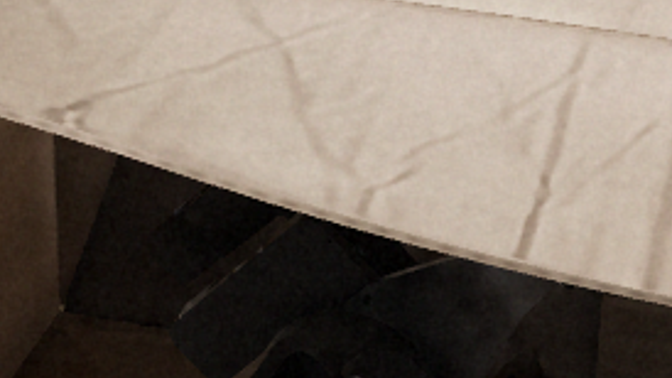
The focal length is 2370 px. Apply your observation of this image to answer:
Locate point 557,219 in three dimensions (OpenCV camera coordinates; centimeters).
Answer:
(5.3, 0.7, 56.4)

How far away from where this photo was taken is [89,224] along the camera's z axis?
0.919 m

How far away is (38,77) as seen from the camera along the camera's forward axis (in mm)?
580

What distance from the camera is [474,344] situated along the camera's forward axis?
2.302ft

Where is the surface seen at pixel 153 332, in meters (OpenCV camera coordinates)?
(-0.069, 0.054, 0.902)

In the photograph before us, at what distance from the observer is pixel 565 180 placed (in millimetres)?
576

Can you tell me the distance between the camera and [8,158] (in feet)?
2.740

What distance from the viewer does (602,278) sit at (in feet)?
1.797

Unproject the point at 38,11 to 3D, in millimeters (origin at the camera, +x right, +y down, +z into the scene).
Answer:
(-78, -46, 618)

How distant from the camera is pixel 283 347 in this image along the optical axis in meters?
0.658

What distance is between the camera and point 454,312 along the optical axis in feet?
2.293

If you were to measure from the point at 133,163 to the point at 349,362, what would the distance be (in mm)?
267

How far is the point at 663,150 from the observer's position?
588mm

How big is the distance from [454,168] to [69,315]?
362 millimetres
